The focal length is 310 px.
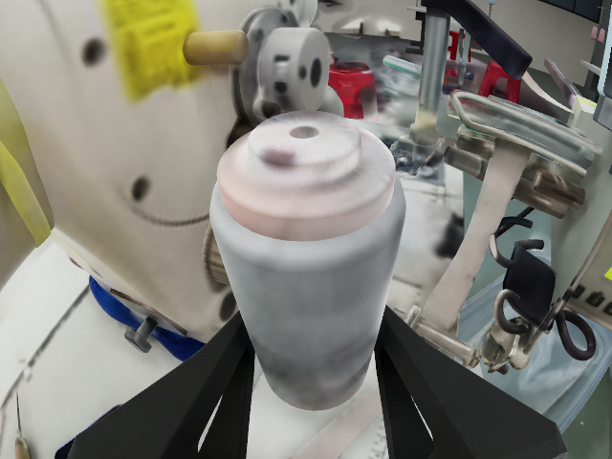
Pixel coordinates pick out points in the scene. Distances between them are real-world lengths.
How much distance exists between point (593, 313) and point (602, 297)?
1.4cm

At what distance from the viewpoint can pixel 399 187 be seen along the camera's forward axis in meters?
0.061

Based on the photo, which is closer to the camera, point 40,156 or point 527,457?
point 527,457

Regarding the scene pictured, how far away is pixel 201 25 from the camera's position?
10.0 cm

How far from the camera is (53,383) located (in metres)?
0.163

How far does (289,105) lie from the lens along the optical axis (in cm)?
14.9

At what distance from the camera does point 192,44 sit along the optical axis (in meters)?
0.093

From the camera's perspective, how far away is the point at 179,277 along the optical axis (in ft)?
0.428

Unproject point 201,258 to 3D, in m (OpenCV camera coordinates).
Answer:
(-0.050, 0.014, 0.143)

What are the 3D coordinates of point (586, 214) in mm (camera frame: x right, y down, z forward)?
(140, -7, 111)

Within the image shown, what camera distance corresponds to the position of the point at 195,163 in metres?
0.123

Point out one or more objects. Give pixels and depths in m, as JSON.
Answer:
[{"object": "gray thread cone", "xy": [345, 215], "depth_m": 0.048}, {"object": "black hooked plate", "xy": [527, 302], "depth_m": 0.133}]

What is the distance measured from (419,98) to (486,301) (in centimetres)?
61.9

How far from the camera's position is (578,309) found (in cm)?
12.5

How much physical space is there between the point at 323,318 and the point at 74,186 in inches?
3.14

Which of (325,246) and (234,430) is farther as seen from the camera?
(234,430)

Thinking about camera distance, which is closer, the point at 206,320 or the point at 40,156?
the point at 40,156

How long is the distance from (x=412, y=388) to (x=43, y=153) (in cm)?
11.3
